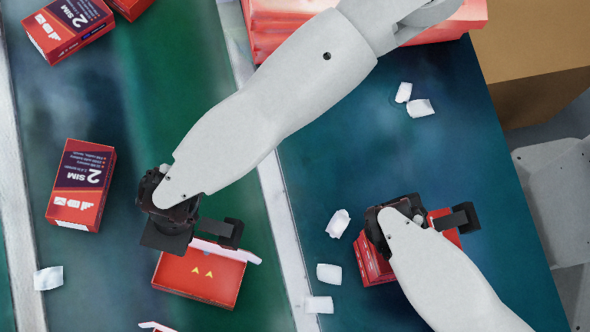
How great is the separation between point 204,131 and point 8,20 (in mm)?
660

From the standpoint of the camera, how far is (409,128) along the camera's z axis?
4.564 ft

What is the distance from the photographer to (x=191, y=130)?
35.86 inches

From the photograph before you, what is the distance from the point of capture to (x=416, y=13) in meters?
0.922

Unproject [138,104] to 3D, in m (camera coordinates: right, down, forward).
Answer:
(-0.286, -0.113, 1.345)

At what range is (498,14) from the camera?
1852 millimetres

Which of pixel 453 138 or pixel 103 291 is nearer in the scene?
pixel 103 291

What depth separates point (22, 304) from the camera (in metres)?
1.202

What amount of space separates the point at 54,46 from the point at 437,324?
2.737 ft

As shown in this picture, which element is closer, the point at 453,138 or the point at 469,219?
the point at 469,219

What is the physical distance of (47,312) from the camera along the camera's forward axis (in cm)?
121.2

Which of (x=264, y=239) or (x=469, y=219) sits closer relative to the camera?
(x=469, y=219)

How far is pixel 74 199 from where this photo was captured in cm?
122.2

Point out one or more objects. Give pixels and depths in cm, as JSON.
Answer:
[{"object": "red tray", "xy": [285, 27], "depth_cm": 129.0}, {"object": "white paper scrap", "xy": [49, 280], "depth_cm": 121.9}, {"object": "shut red box", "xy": [78, 206], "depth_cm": 121.9}]

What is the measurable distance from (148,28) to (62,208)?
0.393 metres

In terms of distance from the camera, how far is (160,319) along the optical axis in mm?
1232

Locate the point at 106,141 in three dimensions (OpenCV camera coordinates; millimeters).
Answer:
(-338, -43, 1315)

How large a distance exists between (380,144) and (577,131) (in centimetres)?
115.6
